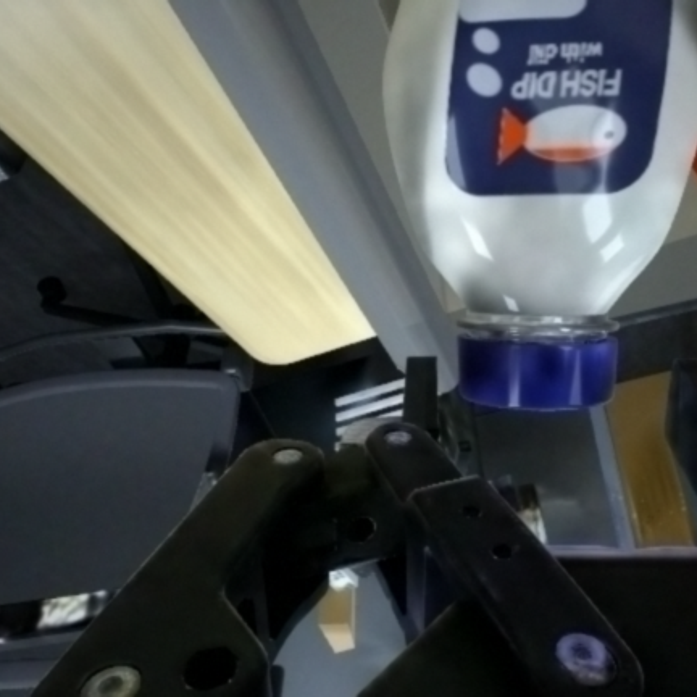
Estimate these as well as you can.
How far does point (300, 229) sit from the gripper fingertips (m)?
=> 0.185 m.
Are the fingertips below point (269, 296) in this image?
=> Yes.
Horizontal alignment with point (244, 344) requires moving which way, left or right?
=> Left.
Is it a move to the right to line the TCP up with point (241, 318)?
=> No.
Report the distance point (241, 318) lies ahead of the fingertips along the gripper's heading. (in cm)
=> 19.0 cm.
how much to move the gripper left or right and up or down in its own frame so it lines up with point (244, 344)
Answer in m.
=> Left by 0.134 m / down by 0.069 m.
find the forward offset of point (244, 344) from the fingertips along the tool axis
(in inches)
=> 7.9 in.
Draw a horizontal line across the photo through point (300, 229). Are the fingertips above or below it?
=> Below.
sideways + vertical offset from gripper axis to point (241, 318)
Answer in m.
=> Left by 0.131 m / down by 0.050 m.
